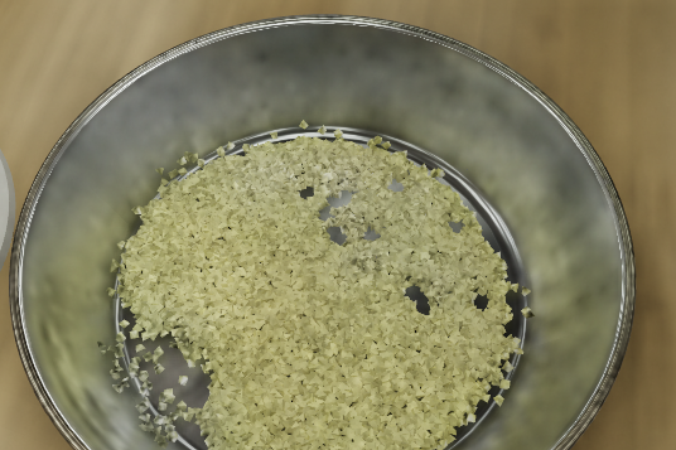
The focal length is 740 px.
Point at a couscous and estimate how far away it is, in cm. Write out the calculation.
Position in the image: (447, 318)
Opposite edges: (382, 313), (505, 303)
Apparent size = √((505 − 382)² + (313 − 303)²) = 123 px
Actual size ≈ 2.7 cm
Depth = focal length × actual size ÷ apparent size = 740 × 2.7 ÷ 123 = 16.2 cm
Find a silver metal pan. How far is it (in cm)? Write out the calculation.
Position in the image: (569, 187)
Opposite edges: (10, 262), (629, 338)
Apparent size = √((629 − 10)² + (338 − 262)²) = 624 px
Actual size ≈ 11.8 cm
Depth = focal length × actual size ÷ apparent size = 740 × 11.8 ÷ 624 = 14.0 cm
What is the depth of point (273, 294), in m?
0.162
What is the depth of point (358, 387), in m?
0.152
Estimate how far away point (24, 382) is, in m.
0.160
